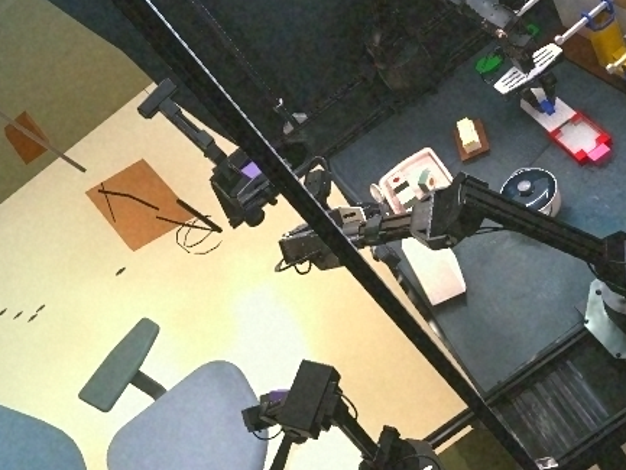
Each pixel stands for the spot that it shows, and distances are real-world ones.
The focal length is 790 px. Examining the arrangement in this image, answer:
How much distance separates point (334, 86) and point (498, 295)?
2.842 feet

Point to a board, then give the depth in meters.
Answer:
[477, 126], 1.791 meters

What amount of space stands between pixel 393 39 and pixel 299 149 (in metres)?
0.46

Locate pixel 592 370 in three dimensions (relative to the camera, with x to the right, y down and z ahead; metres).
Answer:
(0.478, 0.233, 1.338)

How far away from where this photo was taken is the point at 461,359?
148.2 cm

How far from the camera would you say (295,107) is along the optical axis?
2134mm

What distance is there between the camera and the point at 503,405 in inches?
54.57

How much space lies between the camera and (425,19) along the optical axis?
83.71 inches

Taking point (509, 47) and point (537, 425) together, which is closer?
point (537, 425)

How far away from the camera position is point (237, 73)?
6.643ft

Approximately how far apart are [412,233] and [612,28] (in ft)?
2.24

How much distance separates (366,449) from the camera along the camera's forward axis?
4.006 feet

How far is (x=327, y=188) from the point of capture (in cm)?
140.1

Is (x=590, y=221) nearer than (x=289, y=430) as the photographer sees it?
No

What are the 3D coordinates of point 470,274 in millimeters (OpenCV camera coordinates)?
(318, 79, 1584)

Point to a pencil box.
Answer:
(567, 125)

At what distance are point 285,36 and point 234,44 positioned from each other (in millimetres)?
129

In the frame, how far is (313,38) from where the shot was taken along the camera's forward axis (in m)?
2.04
